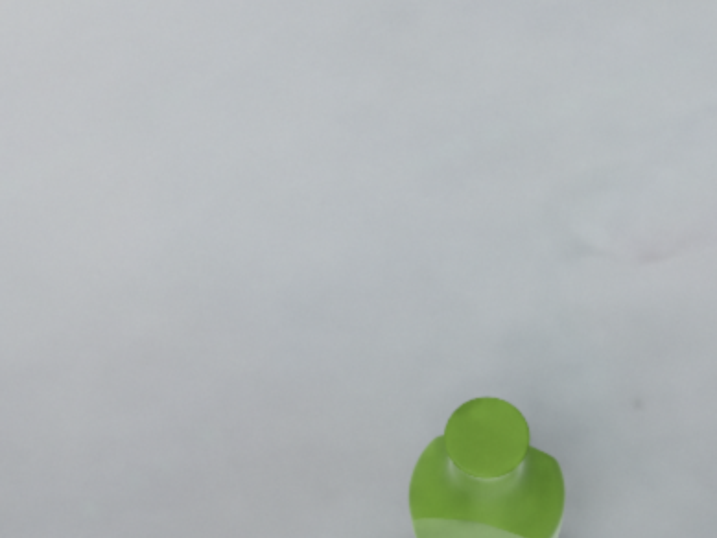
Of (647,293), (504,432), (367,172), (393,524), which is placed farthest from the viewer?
(367,172)

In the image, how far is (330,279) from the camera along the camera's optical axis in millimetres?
551

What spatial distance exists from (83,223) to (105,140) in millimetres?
37

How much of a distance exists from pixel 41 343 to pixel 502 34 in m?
0.213

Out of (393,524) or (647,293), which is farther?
(647,293)

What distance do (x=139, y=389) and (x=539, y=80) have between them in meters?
0.192

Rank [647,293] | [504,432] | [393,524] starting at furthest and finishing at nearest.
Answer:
[647,293] → [393,524] → [504,432]

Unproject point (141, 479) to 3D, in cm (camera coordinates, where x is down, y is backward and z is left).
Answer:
(7.1, -51.9, 7.3)

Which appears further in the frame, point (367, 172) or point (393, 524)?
point (367, 172)

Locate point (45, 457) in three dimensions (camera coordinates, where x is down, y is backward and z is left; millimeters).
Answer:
(65, -526, 107)

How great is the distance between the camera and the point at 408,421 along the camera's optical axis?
0.520m

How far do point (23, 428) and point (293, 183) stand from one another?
0.133 metres

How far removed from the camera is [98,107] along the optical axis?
0.599 metres

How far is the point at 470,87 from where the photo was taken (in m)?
0.588

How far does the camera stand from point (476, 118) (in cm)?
58.0

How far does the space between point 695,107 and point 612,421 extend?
13.3 centimetres

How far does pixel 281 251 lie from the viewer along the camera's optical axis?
1.832 feet

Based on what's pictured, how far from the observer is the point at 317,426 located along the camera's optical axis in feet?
1.714

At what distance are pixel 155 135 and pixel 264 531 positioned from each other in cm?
16.8

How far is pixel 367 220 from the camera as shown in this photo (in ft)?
1.843

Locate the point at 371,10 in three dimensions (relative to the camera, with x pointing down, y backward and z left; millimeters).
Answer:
(-103, -611, -5)

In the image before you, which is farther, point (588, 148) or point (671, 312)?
point (588, 148)

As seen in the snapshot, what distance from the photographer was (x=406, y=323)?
0.539 metres
